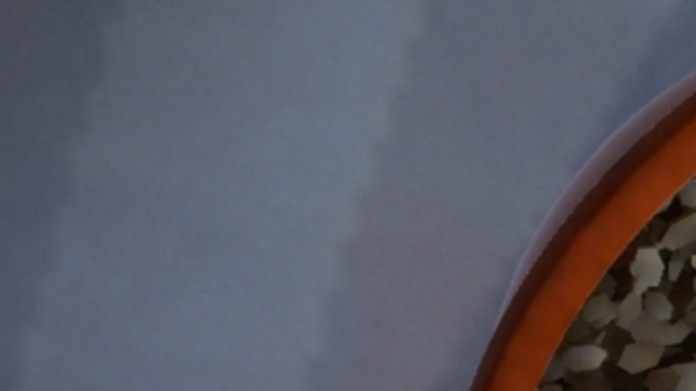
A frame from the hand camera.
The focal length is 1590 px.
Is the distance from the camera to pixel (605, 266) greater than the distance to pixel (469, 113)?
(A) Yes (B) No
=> (B) No
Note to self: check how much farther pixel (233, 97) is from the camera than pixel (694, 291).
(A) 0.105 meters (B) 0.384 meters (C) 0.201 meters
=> (A) 0.105 meters
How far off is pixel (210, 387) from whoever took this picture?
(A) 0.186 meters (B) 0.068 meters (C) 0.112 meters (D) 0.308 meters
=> (D) 0.308 meters
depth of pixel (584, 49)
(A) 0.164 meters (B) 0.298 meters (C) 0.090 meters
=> (B) 0.298 meters
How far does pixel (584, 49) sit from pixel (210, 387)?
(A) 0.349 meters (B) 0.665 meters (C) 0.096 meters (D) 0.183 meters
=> (C) 0.096 meters
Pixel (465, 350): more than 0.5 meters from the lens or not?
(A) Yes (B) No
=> (B) No
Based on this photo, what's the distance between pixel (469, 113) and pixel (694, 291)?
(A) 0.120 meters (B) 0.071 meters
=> (A) 0.120 meters
